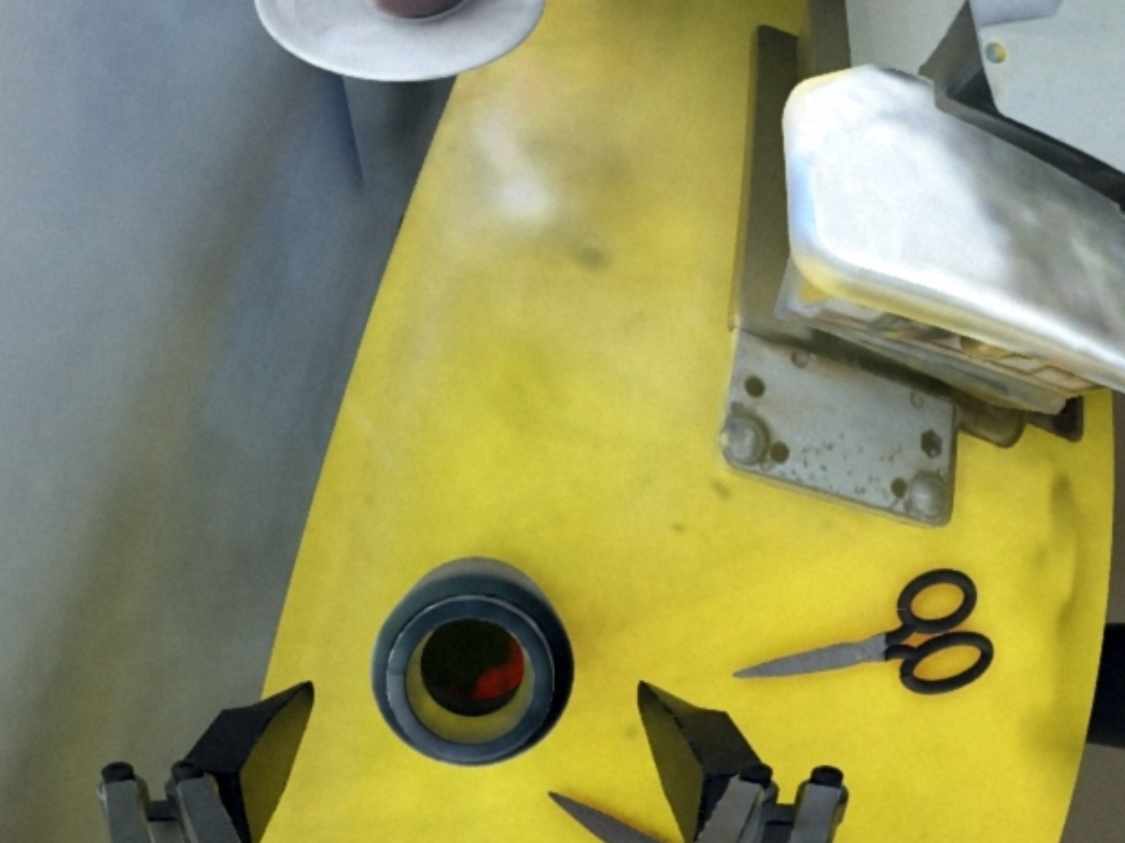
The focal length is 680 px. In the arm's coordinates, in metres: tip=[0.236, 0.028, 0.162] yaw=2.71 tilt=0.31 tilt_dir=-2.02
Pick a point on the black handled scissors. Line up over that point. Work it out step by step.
Black handled scissors: pixel (849, 657)
Going straight down, the gripper lands at: (477, 649)
Error right in the image ≈ 0.188 m
Error up in the image ≈ -0.014 m
Image right, in the arm's axes = (cos(yaw), sin(yaw)) = (cos(2.71), sin(2.71)) = (-0.908, 0.418)
Image up, in the arm's axes = (-sin(yaw), cos(yaw)) = (-0.418, -0.908)
Move = error right * image right + error up * image up = 0.188 * (-0.908, 0.418) + (-0.014) * (-0.418, -0.908) = (-0.165, 0.091) m
Goal = tip + move = (0.236, 0.028) + (-0.165, 0.091) = (0.071, 0.119) m
Length of the move = sqrt((-0.165)^2 + 0.091^2) = 0.188 m
Lined up before the move (within 0.02 m)? 0.188 >= 0.02, so no
